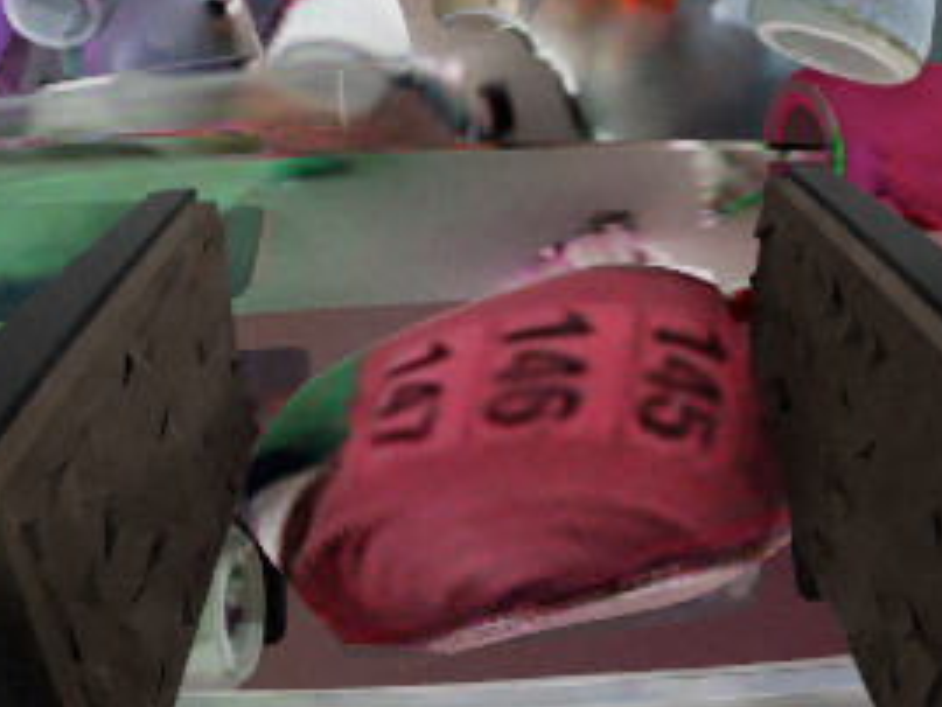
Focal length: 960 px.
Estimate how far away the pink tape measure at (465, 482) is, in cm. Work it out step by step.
Physical size ≈ 4.2 cm
Edge pixels: (259, 545), (759, 395)
Size in the image = sqrt((759 - 259)^2 + (545 - 395)^2) = 522 px
Distance = focal length * physical size / size in the image = 960 * 4.2 / 522 = 7.7 cm
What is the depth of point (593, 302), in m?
0.07
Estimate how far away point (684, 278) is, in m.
0.07
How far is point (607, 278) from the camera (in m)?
0.07
